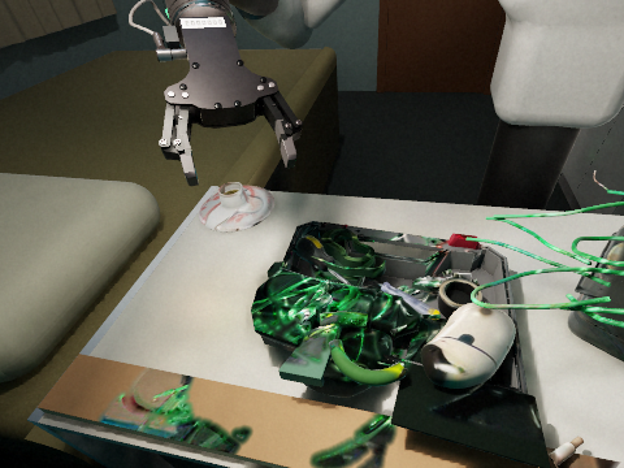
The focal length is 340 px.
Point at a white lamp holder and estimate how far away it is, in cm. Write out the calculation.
Position in the image: (238, 206)
Edges: (201, 207), (273, 207)
Span in pixels = 273 - 201 = 72 px
Physical span ≈ 13.3 cm
Distance from the camera = focal length × physical span / span in pixels = 340 × 13.3 / 72 = 62.8 cm
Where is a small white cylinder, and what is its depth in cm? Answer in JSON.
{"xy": [558, 456], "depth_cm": 29.7}
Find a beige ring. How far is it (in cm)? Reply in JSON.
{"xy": [469, 285], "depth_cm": 42.9}
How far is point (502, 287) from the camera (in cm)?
42.1
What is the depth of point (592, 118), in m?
0.523
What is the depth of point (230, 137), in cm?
109.2
